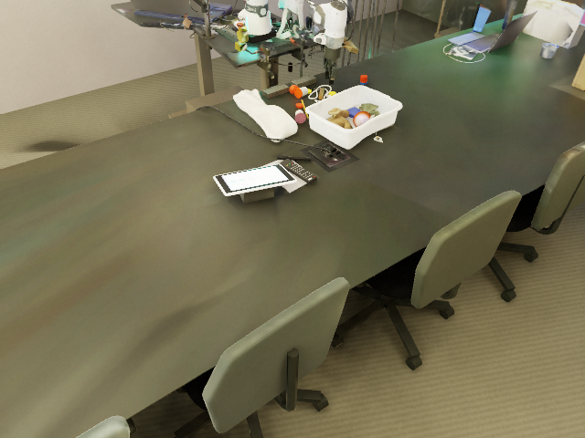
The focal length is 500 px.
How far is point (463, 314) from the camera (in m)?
2.342
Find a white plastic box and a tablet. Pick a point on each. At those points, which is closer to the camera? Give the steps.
White plastic box: at (360, 95), depth ≈ 229.3 cm
Tablet: at (275, 175), depth ≈ 180.8 cm
Depths: 180.8 < 229.3
Answer: tablet
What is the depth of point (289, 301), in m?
1.449
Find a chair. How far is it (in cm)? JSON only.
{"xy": [283, 360], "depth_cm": 136.1}
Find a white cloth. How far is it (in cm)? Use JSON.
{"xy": [251, 103], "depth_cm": 227.8}
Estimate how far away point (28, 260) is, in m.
1.552
